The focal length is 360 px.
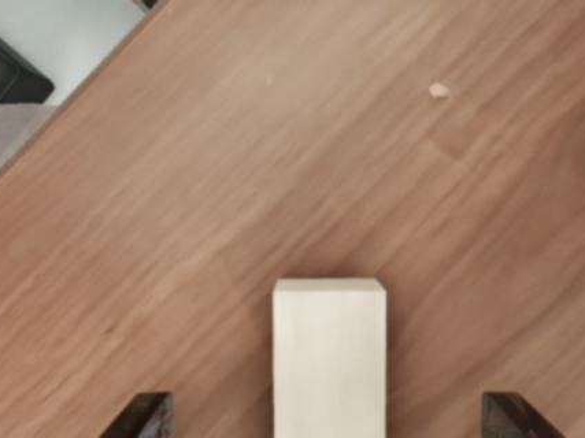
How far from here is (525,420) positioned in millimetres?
65

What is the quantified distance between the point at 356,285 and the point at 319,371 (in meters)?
0.02

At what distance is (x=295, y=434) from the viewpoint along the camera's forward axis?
9.2 cm

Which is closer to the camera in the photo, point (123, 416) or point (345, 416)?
point (123, 416)

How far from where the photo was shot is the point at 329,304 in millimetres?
89

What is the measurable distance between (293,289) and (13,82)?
0.94 m

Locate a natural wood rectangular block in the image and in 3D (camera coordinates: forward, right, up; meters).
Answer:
(308,378), at (0.091, 0.004, -0.040)

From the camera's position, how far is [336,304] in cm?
8.9

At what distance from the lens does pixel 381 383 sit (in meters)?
0.09

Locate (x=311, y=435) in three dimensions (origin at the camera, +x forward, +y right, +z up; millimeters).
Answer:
(91, 5, -55)

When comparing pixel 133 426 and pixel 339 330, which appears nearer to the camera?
pixel 133 426

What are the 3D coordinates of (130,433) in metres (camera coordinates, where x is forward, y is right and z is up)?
(0.064, -0.028, -0.038)

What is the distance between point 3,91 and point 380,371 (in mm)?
946

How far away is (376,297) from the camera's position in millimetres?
89

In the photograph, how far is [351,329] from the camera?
0.09 meters

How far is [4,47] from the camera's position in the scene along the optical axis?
2.638 feet

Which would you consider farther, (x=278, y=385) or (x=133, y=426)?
(x=278, y=385)
